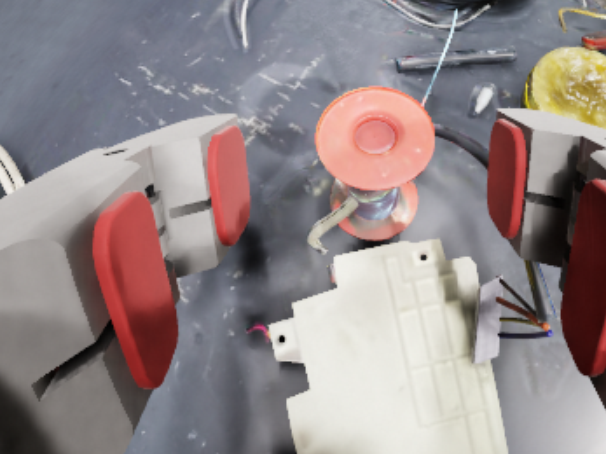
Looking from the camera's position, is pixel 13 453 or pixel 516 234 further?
pixel 516 234

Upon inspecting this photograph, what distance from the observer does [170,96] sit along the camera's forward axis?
267 millimetres

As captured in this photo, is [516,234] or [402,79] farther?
[402,79]

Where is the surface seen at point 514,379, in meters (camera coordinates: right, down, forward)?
(0.099, 0.072, 0.190)

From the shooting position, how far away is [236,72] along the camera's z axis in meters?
0.266

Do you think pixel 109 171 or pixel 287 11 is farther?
pixel 287 11

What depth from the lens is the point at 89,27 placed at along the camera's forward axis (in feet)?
0.997

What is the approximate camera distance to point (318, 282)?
0.219 meters

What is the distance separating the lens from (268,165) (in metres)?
0.242

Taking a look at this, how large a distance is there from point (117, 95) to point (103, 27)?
0.074 meters

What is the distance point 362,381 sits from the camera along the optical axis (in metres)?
0.183

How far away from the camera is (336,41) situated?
263mm

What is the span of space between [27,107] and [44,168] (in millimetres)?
63

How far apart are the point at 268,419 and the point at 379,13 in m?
0.244

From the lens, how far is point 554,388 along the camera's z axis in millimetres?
186

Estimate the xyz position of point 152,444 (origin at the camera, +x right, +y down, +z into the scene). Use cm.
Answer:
(-8.1, 10.6, 20.6)

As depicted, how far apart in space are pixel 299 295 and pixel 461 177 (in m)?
0.103
